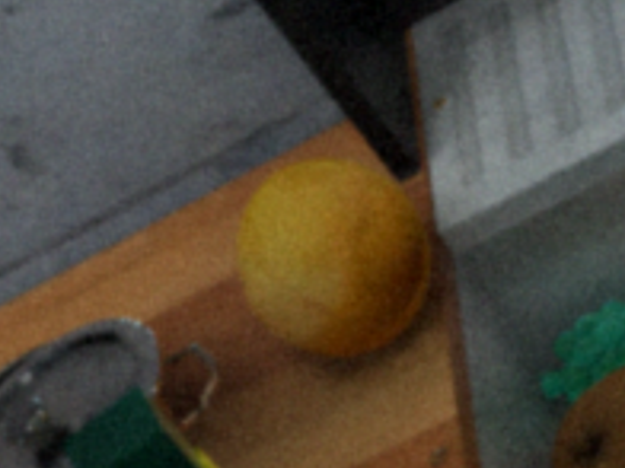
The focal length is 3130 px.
Under 700 mm from the camera, the yellow ball at pixel (365, 246)? (Y/N)
N
For this image, determine the depth of the spot at pixel (148, 68). Use millimetres. Leave out the unit.
1094
Can you measure the spot at pixel (384, 36) to the yellow ball at pixel (365, 246) in millimetres? Leave out the unit.
137
Less than 700 mm between the lens and the spot at pixel (46, 249)? (Y/N)
N
